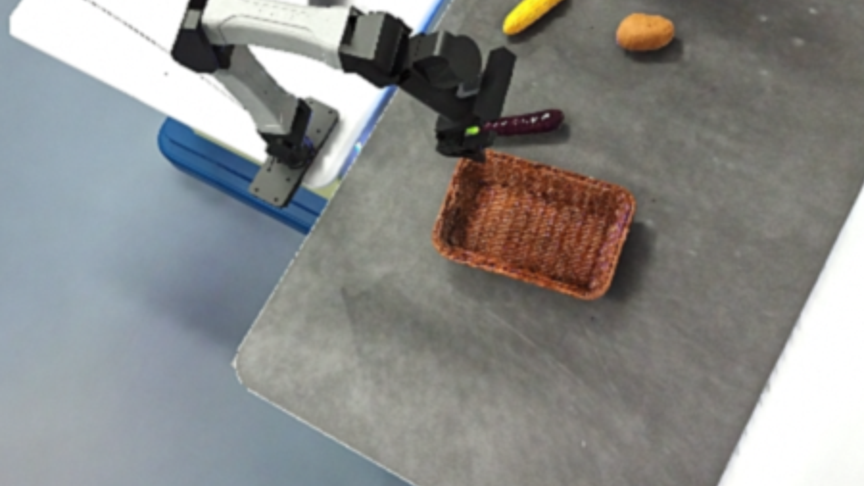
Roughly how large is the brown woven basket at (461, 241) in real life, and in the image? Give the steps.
Physical size ≈ 29.0 cm
Edges: (445, 196), (622, 248)
Size in the image = sqrt((622 - 445)^2 + (248 - 196)^2) = 184 px
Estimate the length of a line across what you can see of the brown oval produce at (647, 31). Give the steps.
Physical size ≈ 9.3 cm
Edges: (616, 31), (673, 31)
Size in the image = 673 - 616 = 57 px
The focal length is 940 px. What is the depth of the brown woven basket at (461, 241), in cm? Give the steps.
Depth = focal length * physical size / size in the image = 940 * 29.0 / 184 = 148.2 cm
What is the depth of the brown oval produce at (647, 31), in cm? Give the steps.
Depth = focal length * physical size / size in the image = 940 * 9.3 / 57 = 153.4 cm
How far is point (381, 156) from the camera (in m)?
1.61
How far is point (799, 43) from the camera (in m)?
1.57
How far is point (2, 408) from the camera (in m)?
2.37
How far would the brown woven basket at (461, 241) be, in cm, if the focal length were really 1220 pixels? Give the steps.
Depth = focal length * physical size / size in the image = 1220 * 29.0 / 184 = 192.3 cm
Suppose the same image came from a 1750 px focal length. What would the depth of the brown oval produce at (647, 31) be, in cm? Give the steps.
Depth = focal length * physical size / size in the image = 1750 * 9.3 / 57 = 285.5 cm
